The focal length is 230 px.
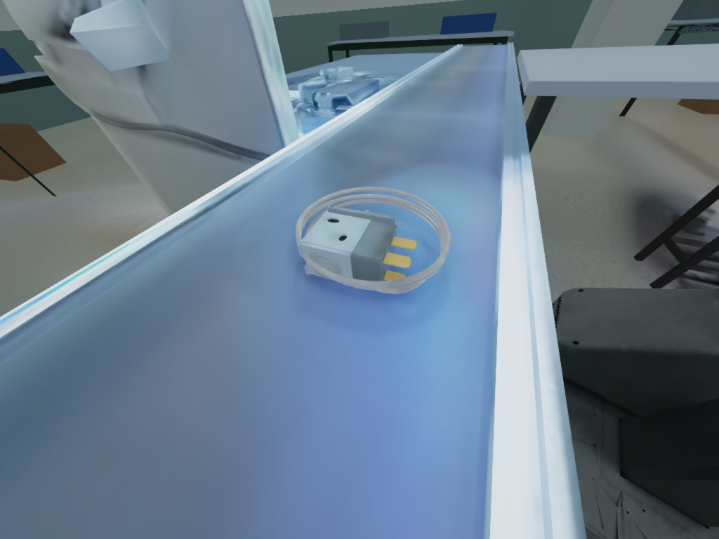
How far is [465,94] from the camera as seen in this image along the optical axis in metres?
0.402

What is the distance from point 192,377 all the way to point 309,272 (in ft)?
0.217

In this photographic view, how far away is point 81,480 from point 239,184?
7.71 inches

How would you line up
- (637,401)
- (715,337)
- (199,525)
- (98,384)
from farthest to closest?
(637,401)
(715,337)
(98,384)
(199,525)

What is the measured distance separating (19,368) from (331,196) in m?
0.164

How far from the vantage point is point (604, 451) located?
1.585ft

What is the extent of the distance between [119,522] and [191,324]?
0.064m

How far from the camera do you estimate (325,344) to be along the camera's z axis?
98mm

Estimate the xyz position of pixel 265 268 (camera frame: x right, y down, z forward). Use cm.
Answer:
(-5.4, -0.1, 13.1)

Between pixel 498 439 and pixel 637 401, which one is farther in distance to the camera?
pixel 637 401

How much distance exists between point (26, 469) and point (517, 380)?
0.547ft

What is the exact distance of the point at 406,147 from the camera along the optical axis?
0.245 metres

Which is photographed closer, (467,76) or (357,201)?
(357,201)

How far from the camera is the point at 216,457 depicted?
73 mm

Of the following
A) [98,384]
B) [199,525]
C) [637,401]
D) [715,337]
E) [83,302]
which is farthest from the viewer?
[637,401]

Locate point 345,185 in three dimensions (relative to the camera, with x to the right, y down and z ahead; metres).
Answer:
(-0.012, -0.072, 0.194)

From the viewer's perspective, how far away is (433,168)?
0.681 feet

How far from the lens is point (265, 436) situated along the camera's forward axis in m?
0.076

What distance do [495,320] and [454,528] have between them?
7.0 cm

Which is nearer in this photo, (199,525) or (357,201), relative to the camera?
(199,525)

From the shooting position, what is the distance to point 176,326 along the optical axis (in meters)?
0.107

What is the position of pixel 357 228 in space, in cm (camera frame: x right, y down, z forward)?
(-0.1, -2.1, 11.4)

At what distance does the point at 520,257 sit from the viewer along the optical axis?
0.411 feet
